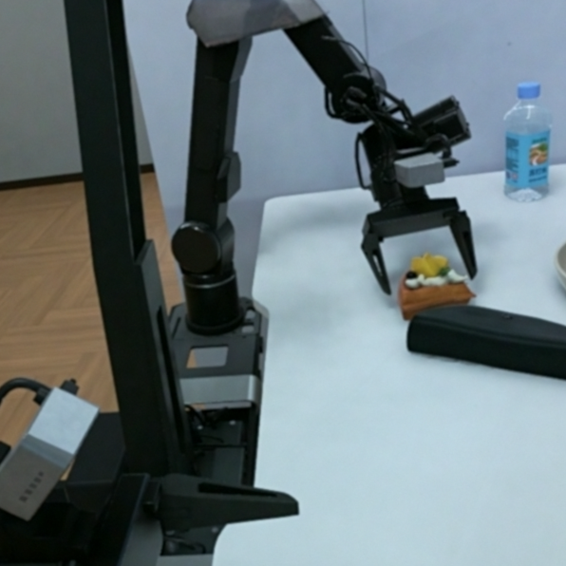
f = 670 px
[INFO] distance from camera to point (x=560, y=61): 43.7 inches
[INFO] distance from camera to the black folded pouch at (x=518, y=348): 24.8 inches
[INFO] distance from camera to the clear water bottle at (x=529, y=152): 39.4 inches
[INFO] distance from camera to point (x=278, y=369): 27.6 inches
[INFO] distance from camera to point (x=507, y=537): 18.7 inches
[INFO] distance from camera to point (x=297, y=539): 19.4 inches
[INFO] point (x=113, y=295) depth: 23.2 inches
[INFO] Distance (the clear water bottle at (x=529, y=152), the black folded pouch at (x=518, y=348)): 18.6 inches
